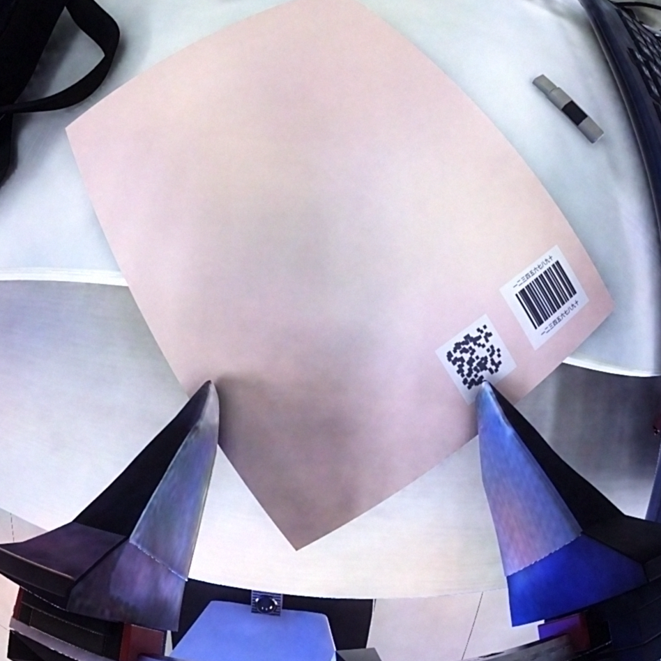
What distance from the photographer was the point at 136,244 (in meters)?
0.118

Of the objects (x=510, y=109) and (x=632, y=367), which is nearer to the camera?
(x=632, y=367)

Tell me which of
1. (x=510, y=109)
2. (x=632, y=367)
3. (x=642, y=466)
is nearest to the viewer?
(x=632, y=367)

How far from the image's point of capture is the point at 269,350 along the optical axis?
11.6 cm

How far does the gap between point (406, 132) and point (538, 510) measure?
0.439 ft

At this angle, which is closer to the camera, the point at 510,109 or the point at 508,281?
the point at 508,281

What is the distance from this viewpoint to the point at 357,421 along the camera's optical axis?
0.114 meters

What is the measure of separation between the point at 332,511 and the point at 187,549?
0.049 meters

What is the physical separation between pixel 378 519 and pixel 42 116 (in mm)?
315

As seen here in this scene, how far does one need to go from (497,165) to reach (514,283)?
0.048 metres

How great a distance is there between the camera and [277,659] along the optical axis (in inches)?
19.26

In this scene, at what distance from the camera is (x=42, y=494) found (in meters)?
0.168

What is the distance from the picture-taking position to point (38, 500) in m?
0.167

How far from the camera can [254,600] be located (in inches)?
25.46

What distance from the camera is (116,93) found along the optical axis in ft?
0.408

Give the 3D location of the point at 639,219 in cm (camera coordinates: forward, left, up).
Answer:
(14.9, -17.7, 6.3)

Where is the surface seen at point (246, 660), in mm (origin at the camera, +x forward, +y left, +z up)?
(473, 155, -626)
